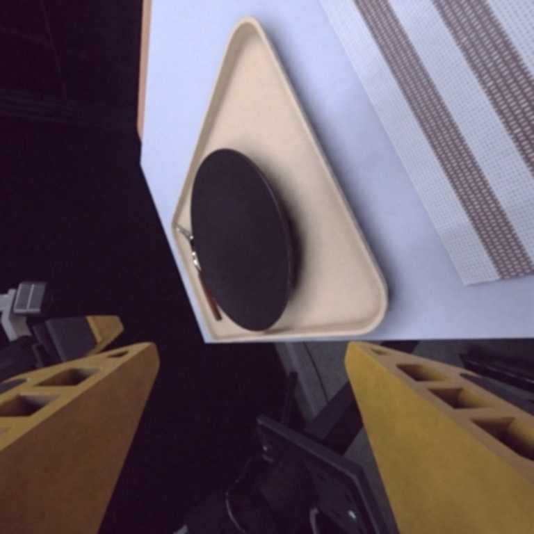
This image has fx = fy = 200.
Q: Up or down, going by the wrist camera, to point the end effector at the black plate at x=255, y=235?
A: Up
Q: Tell me the sideways distance I'd have to cover to line up with the surface at x=334, y=312. I need it in centimeters.
A: Right by 6.7 cm
Q: How far apart are the jaw tips and the fork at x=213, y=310, in centimeters?
A: 29.6 cm
Q: As seen by the hand camera, should the hand move up or down to line up on the surface at x=396, y=71?
A: Up
Q: Approach-axis distance from fingertips to the black plate, please. I need it in centimeters.
A: 14.5 cm
Q: How far ahead of your fingertips is the surface at x=396, y=71, counting only the way the gripper faces, in centimeters?
A: 6.9 cm
Q: how far should the hand go to the side and up or down to be in front of the surface at x=325, y=500
I need it in centimeters.
A: Right by 8.0 cm, down by 29.1 cm
Q: Should the hand be moved left or right to match up with the surface at x=396, y=71?
A: Right
